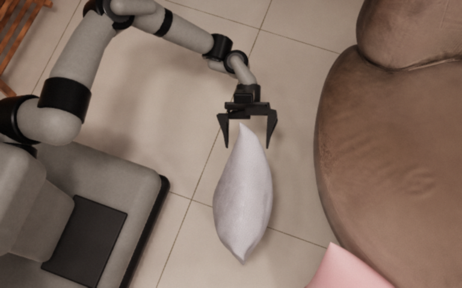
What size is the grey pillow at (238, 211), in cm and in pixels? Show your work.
Physical span: about 23.6 cm
Endpoints: (226, 248), (262, 147)
Span in the image = sqrt((262 - 226)^2 + (248 - 147)^2) = 107 px
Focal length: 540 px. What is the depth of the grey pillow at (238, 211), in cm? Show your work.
Distance from the camera = focal length * physical span / span in the image = 540 * 23.6 / 107 = 119.1 cm
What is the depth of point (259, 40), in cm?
173.3
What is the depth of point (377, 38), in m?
1.196
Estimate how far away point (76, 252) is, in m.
1.330
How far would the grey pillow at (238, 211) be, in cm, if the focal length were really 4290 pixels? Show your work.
Distance from the camera = focal length * physical span / span in the image = 4290 * 23.6 / 107 = 946.2 cm
